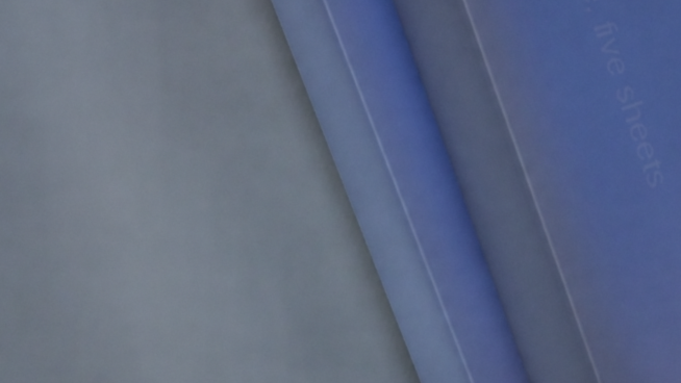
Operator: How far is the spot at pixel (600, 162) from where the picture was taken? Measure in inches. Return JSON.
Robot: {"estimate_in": 5.2}
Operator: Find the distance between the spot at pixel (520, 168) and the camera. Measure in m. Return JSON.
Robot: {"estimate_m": 0.128}
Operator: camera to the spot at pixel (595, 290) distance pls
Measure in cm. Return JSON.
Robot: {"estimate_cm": 12.8}
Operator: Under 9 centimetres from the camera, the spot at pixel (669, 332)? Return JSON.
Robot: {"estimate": false}
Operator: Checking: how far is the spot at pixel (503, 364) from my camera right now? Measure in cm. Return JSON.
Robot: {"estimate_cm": 14.2}
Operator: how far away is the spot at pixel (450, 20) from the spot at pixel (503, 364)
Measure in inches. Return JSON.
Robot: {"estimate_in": 2.0}
